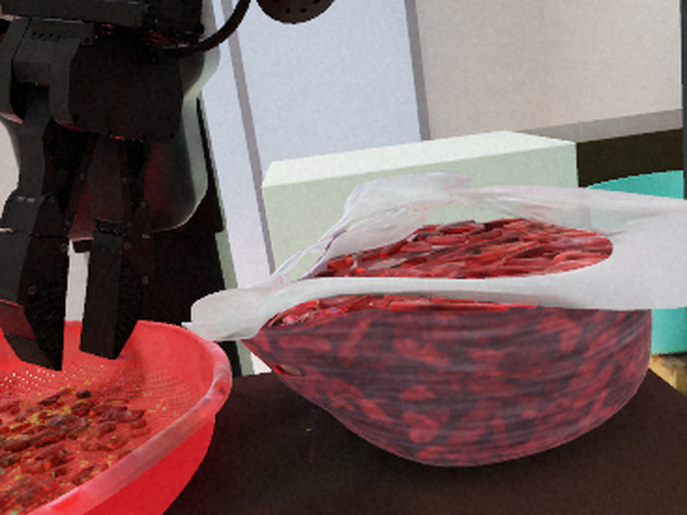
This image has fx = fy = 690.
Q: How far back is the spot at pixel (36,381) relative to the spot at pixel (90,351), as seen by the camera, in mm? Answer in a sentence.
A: The depth gap between the spot at pixel (90,351) and the farther spot at pixel (36,381) is 338mm.
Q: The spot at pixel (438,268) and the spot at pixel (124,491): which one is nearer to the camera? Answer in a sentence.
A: Measured from the camera, the closer of the spot at pixel (438,268) and the spot at pixel (124,491) is the spot at pixel (124,491).
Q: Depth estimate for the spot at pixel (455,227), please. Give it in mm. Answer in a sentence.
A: The spot at pixel (455,227) appears at a camera distance of 662mm.
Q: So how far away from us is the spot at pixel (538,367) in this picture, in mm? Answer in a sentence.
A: Judging by eye, the spot at pixel (538,367) is 447mm from the camera.
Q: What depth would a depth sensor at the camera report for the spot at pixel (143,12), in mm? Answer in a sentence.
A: The distance from the camera to the spot at pixel (143,12) is 344mm.
